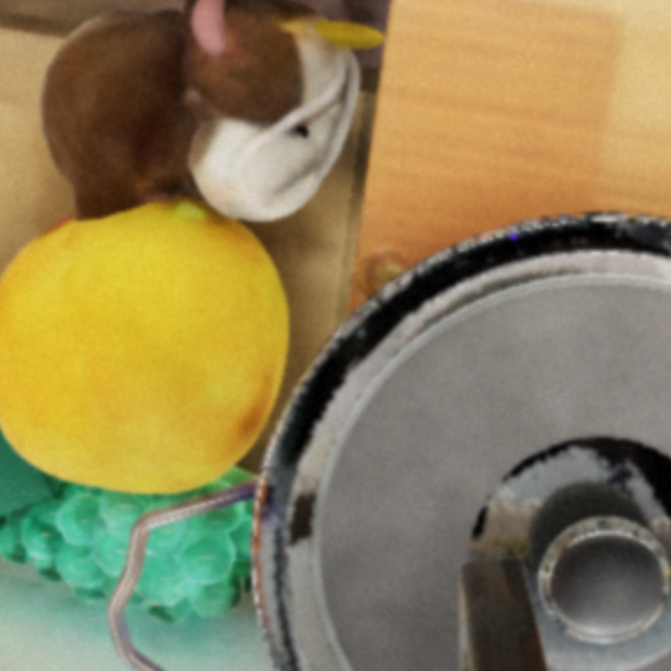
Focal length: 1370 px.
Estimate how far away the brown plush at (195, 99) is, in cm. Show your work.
Real size ≈ 6.1 cm
Edge pixels: (40, 99), (356, 99)
Size in the image = 356 - 40 = 316 px
Distance from the camera = focal length · real size / size in the image = 1370 · 6.1 / 316 = 26.4 cm
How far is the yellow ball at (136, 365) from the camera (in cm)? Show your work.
Real size ≈ 5.8 cm
Edge pixels: (136, 207), (136, 493)
Size in the image = 493 - 207 = 286 px
Distance from the camera = focal length · real size / size in the image = 1370 · 5.8 / 286 = 27.8 cm
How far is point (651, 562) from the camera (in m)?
0.19
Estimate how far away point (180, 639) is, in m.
0.31
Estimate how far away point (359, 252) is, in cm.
21.9
